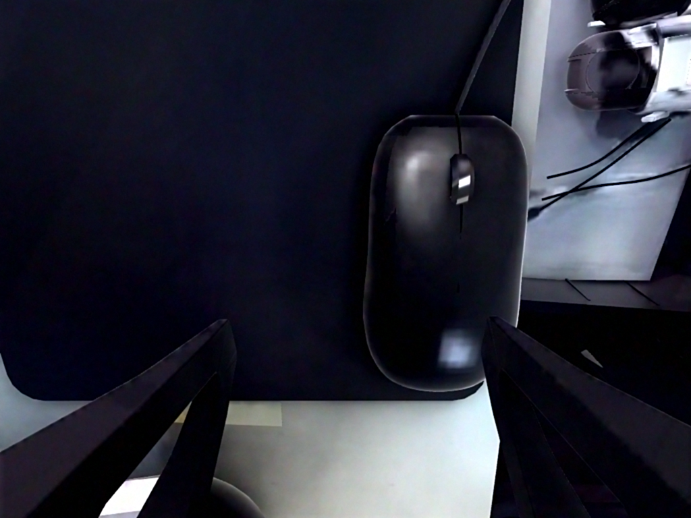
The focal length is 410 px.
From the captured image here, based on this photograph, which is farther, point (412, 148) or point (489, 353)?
point (412, 148)

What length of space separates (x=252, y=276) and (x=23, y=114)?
107 millimetres

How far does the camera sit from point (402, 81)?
0.15 metres

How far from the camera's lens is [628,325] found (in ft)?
2.35

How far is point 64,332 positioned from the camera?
0.19 m

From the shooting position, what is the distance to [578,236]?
2.496 ft

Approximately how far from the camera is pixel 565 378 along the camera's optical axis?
0.251 ft

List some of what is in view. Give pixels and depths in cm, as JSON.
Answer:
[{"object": "mouse cable", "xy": [473, 67], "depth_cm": 14.4}, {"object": "black computer mouse", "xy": [436, 311], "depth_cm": 13.8}]

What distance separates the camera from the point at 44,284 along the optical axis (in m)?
0.18

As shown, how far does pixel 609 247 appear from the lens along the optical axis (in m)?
0.77

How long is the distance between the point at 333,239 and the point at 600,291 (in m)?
0.74

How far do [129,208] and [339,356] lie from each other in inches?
4.33

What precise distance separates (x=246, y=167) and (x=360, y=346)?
0.09 metres

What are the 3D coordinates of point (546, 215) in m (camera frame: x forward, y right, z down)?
(0.751, 0.369, -0.080)

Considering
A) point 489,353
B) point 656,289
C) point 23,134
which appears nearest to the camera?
point 489,353

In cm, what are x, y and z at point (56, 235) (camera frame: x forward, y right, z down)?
(17.3, -12.2, -1.0)

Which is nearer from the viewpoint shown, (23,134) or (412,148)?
(412,148)

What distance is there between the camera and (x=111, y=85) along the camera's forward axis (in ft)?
0.51
